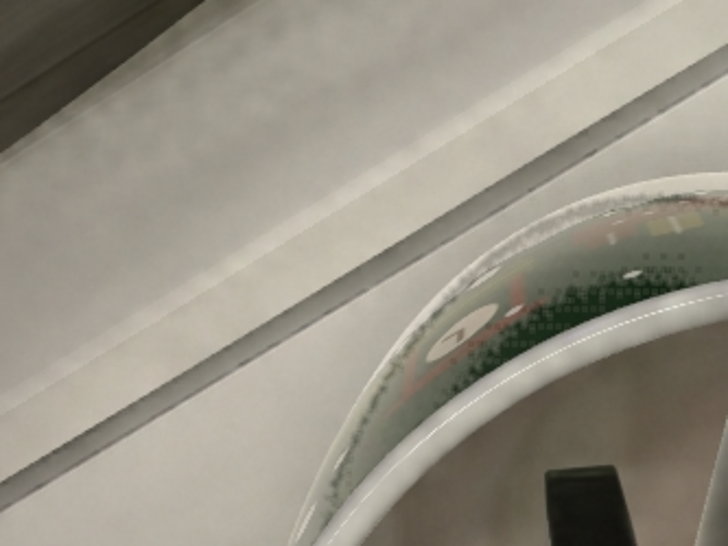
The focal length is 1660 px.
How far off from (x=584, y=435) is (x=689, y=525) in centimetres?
2.1

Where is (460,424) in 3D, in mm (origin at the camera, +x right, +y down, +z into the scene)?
(9, 14, 157)

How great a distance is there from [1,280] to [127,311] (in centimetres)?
2.7

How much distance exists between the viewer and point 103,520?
259 millimetres

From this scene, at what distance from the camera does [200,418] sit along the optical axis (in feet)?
0.833

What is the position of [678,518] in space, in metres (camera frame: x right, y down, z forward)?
(0.047, 0.037, 0.248)

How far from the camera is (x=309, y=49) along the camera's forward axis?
264 mm

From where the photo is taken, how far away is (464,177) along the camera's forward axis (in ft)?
0.798

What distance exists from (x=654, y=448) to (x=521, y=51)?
62mm

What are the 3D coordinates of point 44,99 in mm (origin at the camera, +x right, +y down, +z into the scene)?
(-240, -131, 1256)

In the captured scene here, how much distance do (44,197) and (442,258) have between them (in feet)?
0.238

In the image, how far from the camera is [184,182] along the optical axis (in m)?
0.260

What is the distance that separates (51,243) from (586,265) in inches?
4.70

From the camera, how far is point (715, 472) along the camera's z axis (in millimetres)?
163

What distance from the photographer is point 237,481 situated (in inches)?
10.09

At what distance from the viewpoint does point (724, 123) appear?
238 millimetres

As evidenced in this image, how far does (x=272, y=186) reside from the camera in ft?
0.824
